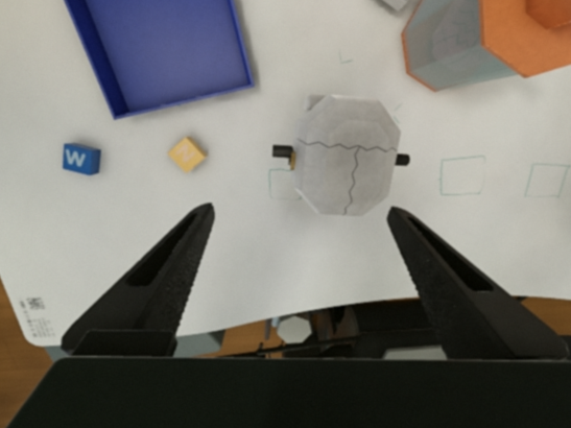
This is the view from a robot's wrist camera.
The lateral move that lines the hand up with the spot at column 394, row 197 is 13.1 centimetres to the right.
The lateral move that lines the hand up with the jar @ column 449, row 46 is 12.8 centimetres to the right.
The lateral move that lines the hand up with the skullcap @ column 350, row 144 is 3.7 centimetres to the right.
